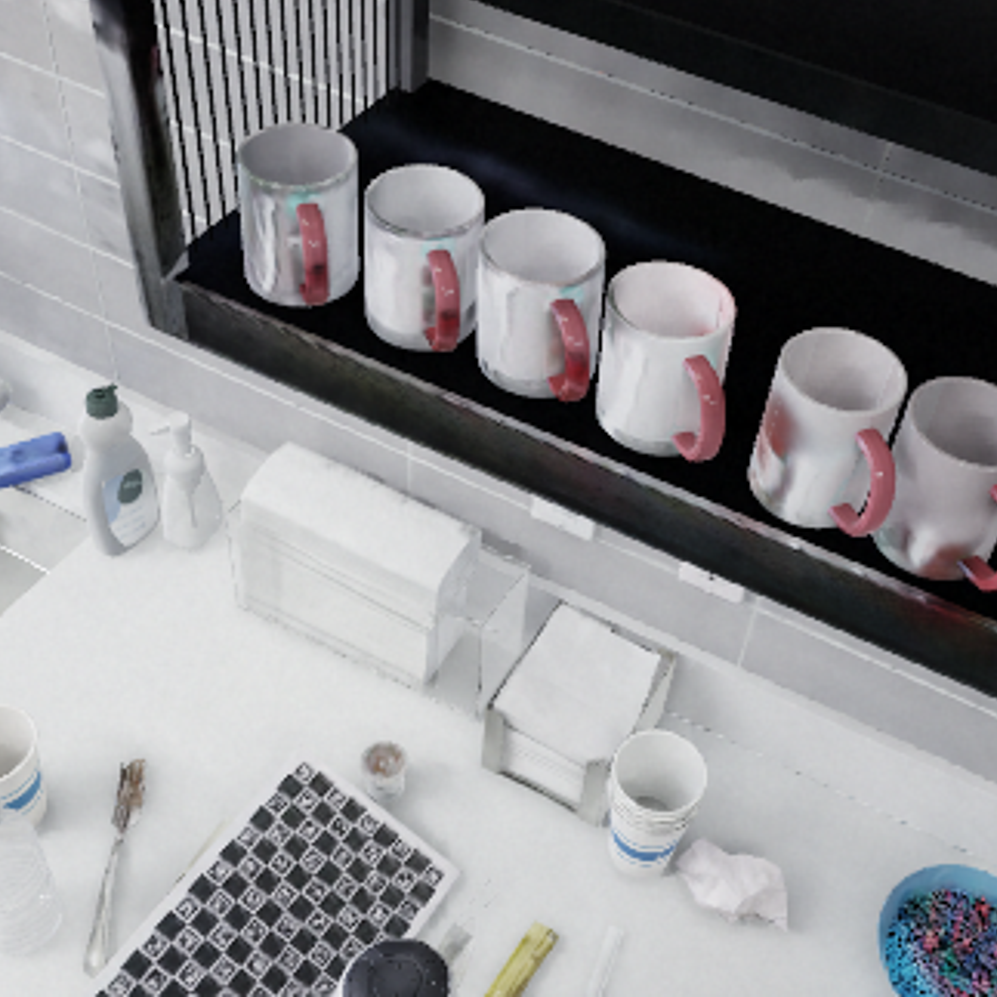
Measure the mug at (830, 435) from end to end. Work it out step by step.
Real size ≈ 11.6 cm
Edge pixels: (813, 527), (850, 330)
Apparent size = sqrt((850 - 813)^2 + (527 - 330)^2) = 200 px
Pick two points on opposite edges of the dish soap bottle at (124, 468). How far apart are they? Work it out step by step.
Real size ≈ 7.6 cm
Edge pixels: (83, 476), (151, 463)
Apparent size = sqrt((151 - 83)^2 + (476 - 463)^2) = 69 px
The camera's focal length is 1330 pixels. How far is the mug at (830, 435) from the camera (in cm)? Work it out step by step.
Distance = focal length * real size / apparent size = 1330 * 11.6 / 200 = 77.1 cm
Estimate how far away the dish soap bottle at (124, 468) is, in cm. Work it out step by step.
Distance = focal length * real size / apparent size = 1330 * 7.6 / 69 = 146.5 cm
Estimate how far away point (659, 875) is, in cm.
131.7
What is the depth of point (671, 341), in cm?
74.4
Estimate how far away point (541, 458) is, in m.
0.82
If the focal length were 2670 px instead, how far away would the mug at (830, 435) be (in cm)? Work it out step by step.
Distance = focal length * real size / apparent size = 2670 * 11.6 / 200 = 154.9 cm
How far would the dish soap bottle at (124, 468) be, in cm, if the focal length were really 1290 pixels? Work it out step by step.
Distance = focal length * real size / apparent size = 1290 * 7.6 / 69 = 142.1 cm
